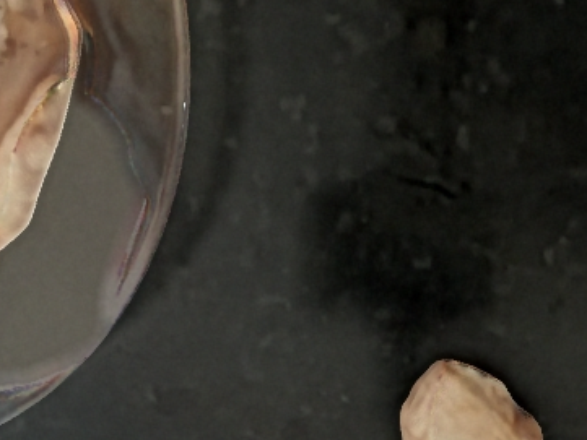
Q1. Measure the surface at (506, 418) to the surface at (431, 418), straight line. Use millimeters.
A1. 21

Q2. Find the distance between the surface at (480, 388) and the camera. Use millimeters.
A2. 200

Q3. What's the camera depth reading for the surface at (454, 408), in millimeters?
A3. 201

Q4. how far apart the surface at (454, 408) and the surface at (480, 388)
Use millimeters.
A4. 9

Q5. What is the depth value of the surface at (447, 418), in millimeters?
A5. 202

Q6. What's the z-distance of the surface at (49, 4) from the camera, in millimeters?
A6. 180

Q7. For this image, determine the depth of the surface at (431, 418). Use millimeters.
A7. 205

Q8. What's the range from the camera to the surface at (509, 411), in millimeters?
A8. 199

